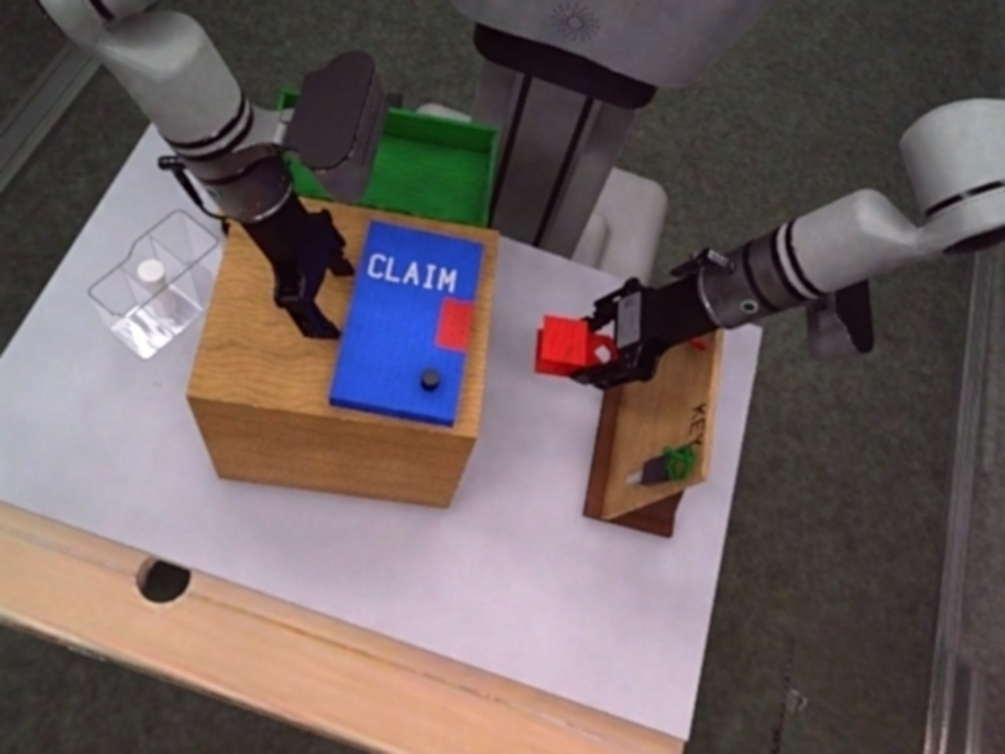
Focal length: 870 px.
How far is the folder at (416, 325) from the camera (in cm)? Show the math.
Actual size ≈ 10.4 cm
Edge pixels: (348, 312), (469, 336)
Size in the image = √((469 − 348)² + (336 − 312)²) = 123 px
Depth = focal length × actual size ÷ size in the image = 870 × 10.4 ÷ 123 = 73.6 cm
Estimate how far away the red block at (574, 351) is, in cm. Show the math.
Actual size ≈ 4.7 cm
Edge pixels: (572, 370), (580, 320)
Size in the image = √((580 − 572)² + (370 − 320)²) = 51 px
Depth = focal length × actual size ÷ size in the image = 870 × 4.7 ÷ 51 = 80.2 cm
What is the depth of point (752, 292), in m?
0.626
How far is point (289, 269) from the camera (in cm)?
68.5
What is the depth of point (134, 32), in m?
0.491
